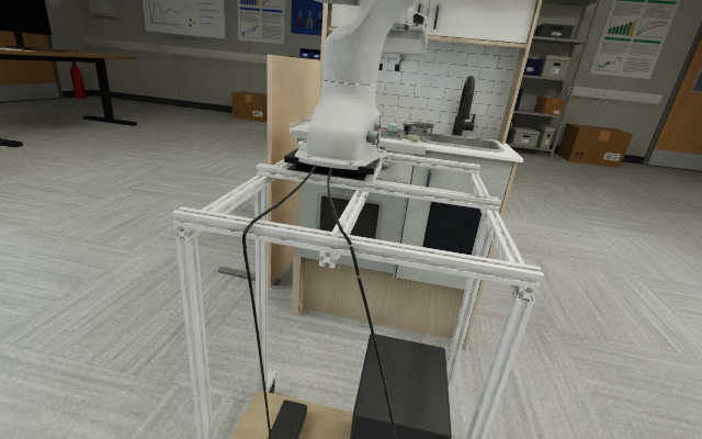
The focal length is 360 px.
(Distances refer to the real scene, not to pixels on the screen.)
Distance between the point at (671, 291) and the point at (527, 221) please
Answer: Roughly 2.8 feet.
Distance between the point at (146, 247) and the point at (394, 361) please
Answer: Roughly 4.7 feet.
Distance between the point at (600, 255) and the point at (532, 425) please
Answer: Roughly 4.8 feet.
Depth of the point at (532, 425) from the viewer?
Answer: Estimated at 3.3 feet.
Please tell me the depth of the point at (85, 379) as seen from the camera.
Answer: Depth: 3.3 feet.
